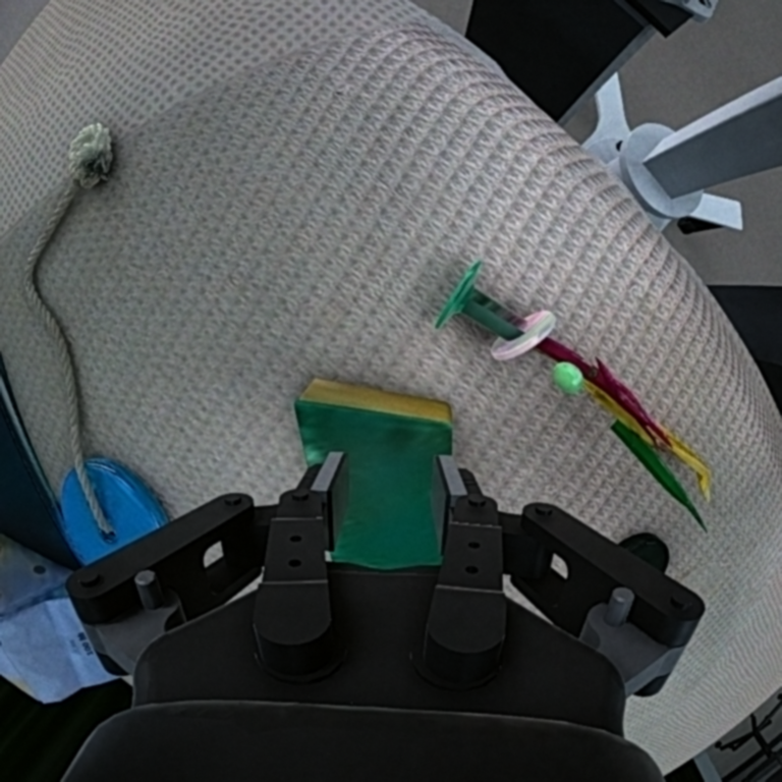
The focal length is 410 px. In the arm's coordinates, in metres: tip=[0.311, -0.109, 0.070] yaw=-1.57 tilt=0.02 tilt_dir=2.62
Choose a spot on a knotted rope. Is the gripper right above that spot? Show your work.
Knotted rope: pixel (97, 159)
Going straight down, the gripper lands at: (392, 443)
Gap right in the picture: about -0.189 m
Gap up in the picture: about 0.164 m
Picture right, in the arm's axes = (cos(yaw), sin(yaw)) = (cos(-1.57), sin(-1.57)) = (0.001, -1.000)
Picture up, in the arm's axes = (-sin(yaw), cos(yaw)) = (1.000, 0.001)
Move = gap right * picture right + gap up * picture up = -0.189 * (0.001, -1.000) + 0.164 * (1.000, 0.001) = (0.164, 0.189) m
Goal = tip + move = (0.311, -0.109) + (0.164, 0.189) = (0.475, 0.080) m
Distance to move = sqrt(0.164^2 + 0.189^2) = 0.250 m
Lined up (within 0.02 m)? 0.250 >= 0.02, so no
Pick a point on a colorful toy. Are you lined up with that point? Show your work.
Colorful toy: pixel (640, 439)
Going straight down, the gripper lands at: (392, 443)
Gap right in the picture: about 0.117 m
Gap up in the picture: about 0.012 m
Picture right, in the arm's axes = (cos(yaw), sin(yaw)) = (cos(-1.57), sin(-1.57)) = (0.001, -1.000)
Picture up, in the arm's axes = (-sin(yaw), cos(yaw)) = (1.000, 0.001)
Move = gap right * picture right + gap up * picture up = 0.117 * (0.001, -1.000) + 0.012 * (1.000, 0.001) = (0.012, -0.117) m
Goal = tip + move = (0.311, -0.109) + (0.012, -0.117) = (0.323, -0.226) m
Distance to move = sqrt(0.012^2 + (-0.117)^2) = 0.118 m
Lined up (within 0.02 m)? 0.118 >= 0.02, so no
